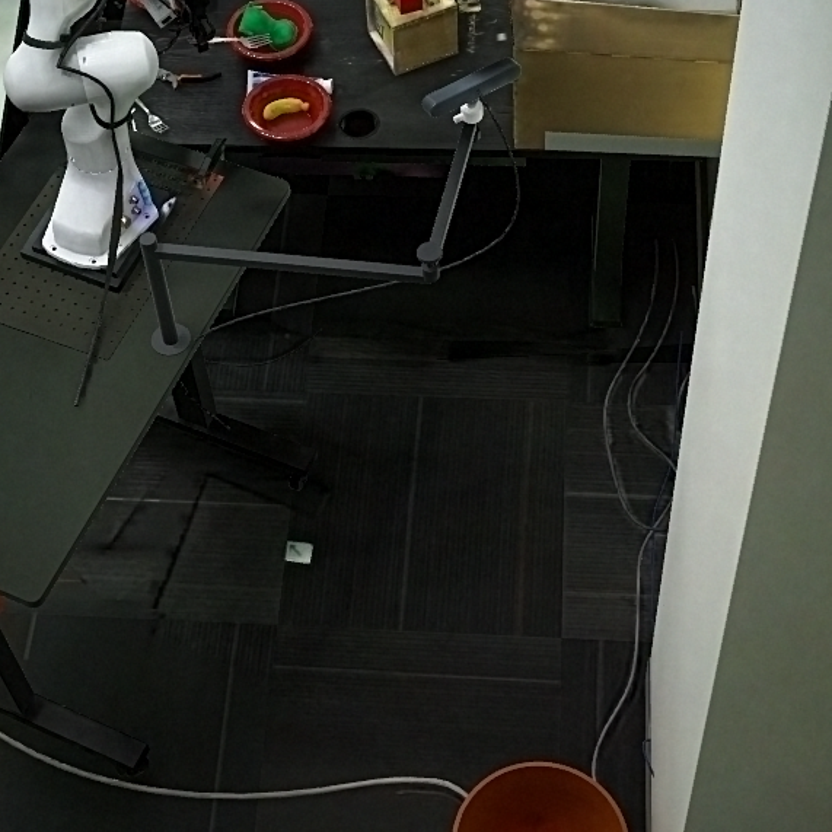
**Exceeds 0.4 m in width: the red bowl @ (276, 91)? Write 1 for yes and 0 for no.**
0

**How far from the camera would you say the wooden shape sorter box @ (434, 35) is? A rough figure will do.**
3.9 m.

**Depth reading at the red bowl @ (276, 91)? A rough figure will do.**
3.9 m.

